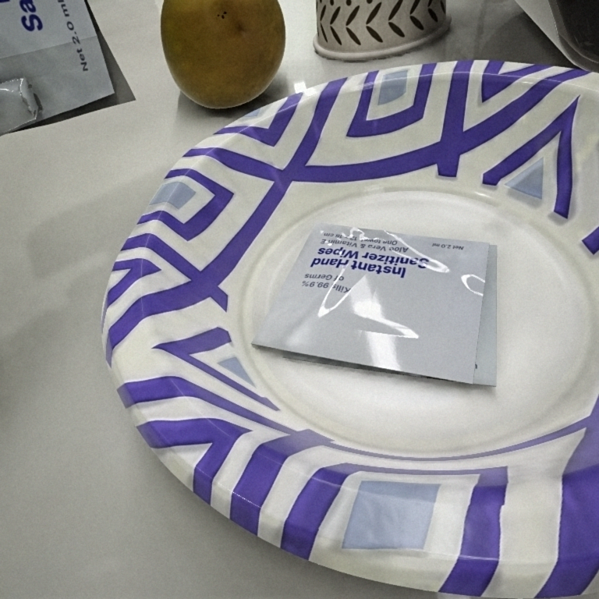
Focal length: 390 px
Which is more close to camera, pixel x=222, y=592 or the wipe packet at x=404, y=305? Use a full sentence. Depth-wise, of pixel x=222, y=592 and the wipe packet at x=404, y=305, the nearer is pixel x=222, y=592.
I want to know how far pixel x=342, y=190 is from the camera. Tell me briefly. By my estimate, pixel x=342, y=190 is 15.0 cm from the camera.
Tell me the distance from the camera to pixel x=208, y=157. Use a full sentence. Relative to the camera, pixel x=208, y=157 sits at a depth of 12.5 cm.
